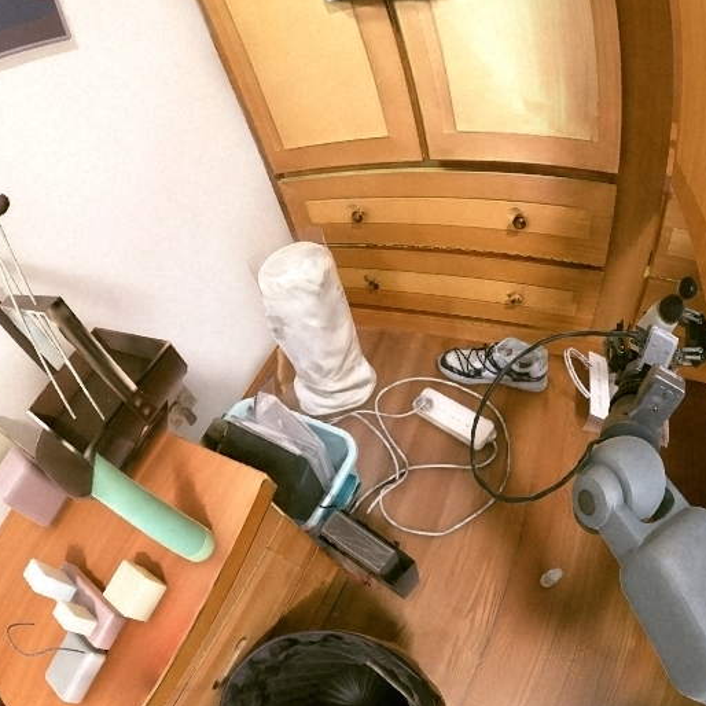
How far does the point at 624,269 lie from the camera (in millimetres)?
695

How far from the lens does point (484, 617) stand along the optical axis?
581mm

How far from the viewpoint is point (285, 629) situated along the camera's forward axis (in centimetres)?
47.9

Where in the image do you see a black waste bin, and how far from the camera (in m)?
(356, 701), 0.500 m

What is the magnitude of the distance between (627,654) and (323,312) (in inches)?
36.53

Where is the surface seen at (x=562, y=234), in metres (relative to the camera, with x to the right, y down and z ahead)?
(0.434, -0.244, 0.691)

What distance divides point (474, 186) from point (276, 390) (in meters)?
0.71

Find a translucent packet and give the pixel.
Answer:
[267,414]

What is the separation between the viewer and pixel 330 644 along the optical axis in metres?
0.40

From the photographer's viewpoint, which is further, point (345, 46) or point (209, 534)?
point (345, 46)

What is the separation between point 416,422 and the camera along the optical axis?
0.92 meters

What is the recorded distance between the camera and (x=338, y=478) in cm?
66.5

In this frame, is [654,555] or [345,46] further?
[345,46]

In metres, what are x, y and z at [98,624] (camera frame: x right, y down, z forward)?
(-0.239, 0.264, 0.247)

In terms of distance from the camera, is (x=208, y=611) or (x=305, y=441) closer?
(x=208, y=611)

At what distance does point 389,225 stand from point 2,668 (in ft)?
3.52

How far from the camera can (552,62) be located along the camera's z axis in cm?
45.4

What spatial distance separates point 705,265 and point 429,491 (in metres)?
0.67

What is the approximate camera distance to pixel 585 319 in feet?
2.66
